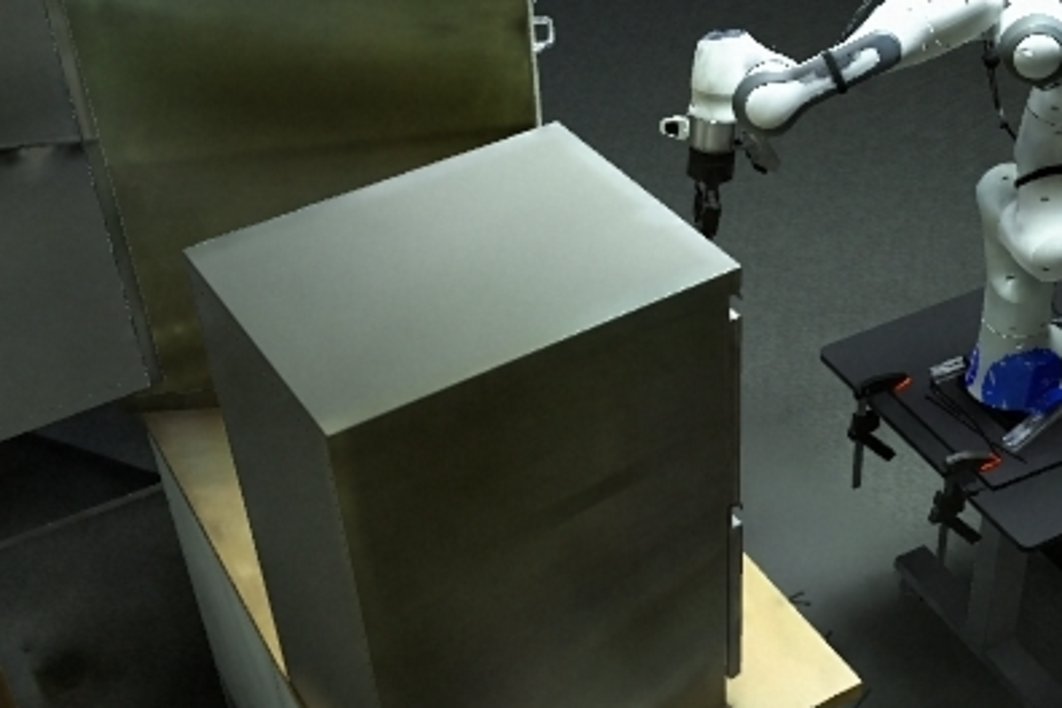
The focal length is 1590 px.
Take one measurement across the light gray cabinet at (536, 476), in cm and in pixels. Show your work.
Actual size ≈ 60.0 cm
Opposite edges: (255, 547), (739, 425)
Size in pixels = √((739 - 255)² + (547 - 425)²) = 499 px
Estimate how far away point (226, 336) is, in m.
1.675
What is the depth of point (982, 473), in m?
2.641
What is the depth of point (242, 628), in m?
2.564
